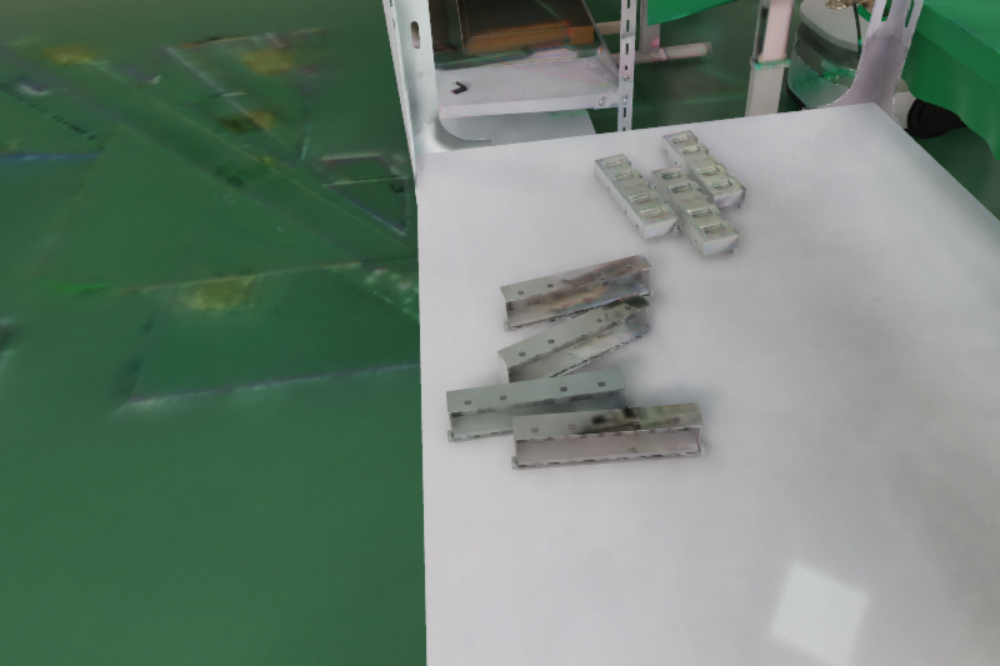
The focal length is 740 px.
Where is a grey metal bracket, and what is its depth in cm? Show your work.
Position in the image: (629, 430)
Edges: (513, 443), (701, 429)
Apparent size = sqrt((701 - 513)**2 + (443 - 429)**2) = 189 px
Real size ~ 11.8 cm
Distance from the camera = focal length * real size / apparent size = 740 * 11.8 / 189 = 46.2 cm
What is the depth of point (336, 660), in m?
1.082
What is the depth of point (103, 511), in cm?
130.4
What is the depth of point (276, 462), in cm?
136.4
